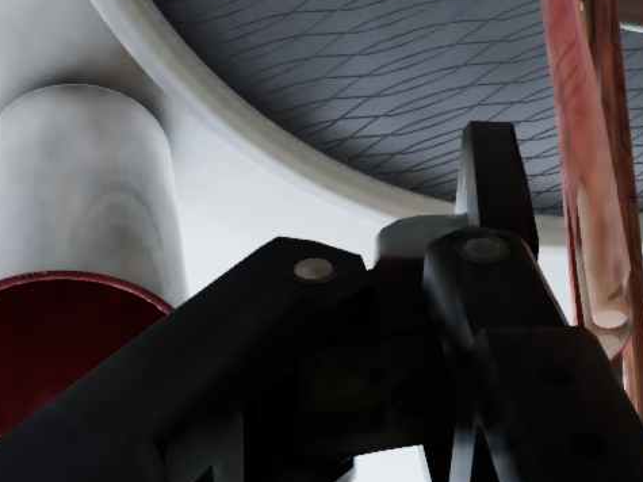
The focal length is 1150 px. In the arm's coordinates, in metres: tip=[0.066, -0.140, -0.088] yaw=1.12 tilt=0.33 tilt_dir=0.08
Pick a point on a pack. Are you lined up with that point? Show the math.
Pack: pixel (578, 104)
Where the gripper would land: (581, 172)
Offset right in the picture ≈ 0.003 m
Offset up in the picture ≈ 0.004 m
Picture right, in the arm's axes = (cos(yaw), sin(yaw)) = (cos(1.12), sin(1.12)) = (0.436, 0.900)
Picture up, in the arm's axes = (-sin(yaw), cos(yaw)) = (-0.900, 0.436)
Move = offset right * picture right + offset up * picture up = 0.003 * (0.436, 0.900) + 0.004 * (-0.900, 0.436) = (-0.002, 0.004) m
Goal = tip + move = (0.066, -0.140) + (-0.002, 0.004) = (0.064, -0.136) m
Distance to move = sqrt((-0.002)^2 + 0.004^2) = 0.004 m
Lined up (within 0.02 m)? 0.004 < 0.02, so yes
